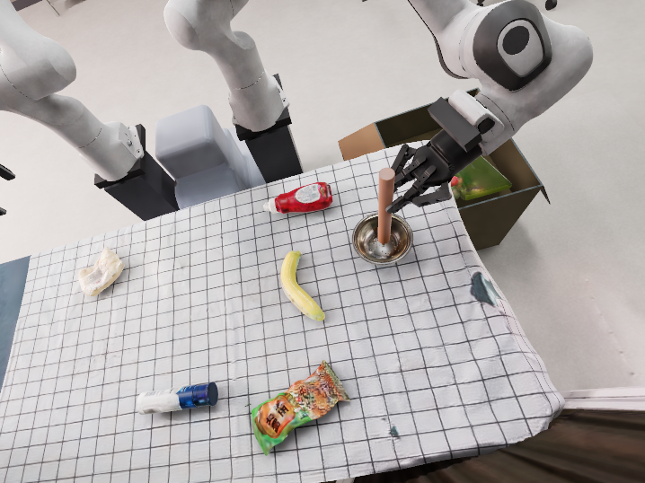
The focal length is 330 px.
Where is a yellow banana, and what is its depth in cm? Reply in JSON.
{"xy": [299, 296], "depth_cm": 76.1}
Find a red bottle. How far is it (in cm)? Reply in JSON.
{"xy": [297, 200], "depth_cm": 84.0}
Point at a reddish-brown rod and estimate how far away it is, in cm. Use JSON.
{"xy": [386, 197], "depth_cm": 58.0}
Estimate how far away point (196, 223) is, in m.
0.949
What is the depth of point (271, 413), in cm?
66.5
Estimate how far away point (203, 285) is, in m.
0.865
